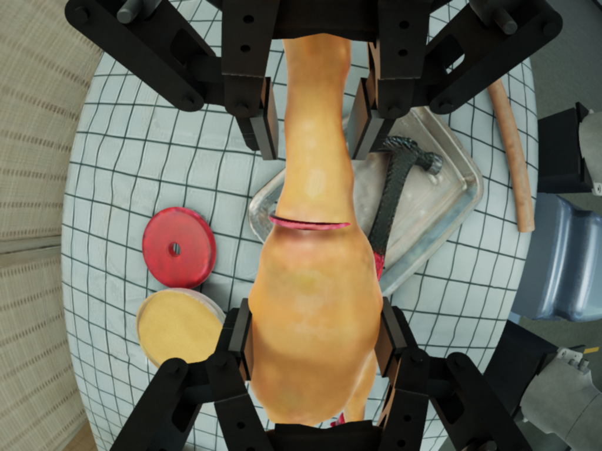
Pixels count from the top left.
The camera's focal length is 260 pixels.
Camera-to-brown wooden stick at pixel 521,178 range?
262 mm

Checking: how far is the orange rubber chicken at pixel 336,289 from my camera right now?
102 mm

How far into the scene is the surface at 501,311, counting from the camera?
293 mm

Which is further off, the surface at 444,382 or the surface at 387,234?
The surface at 387,234

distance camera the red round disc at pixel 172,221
271 mm

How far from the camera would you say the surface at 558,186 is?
391 mm

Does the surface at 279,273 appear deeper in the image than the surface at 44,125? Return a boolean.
False

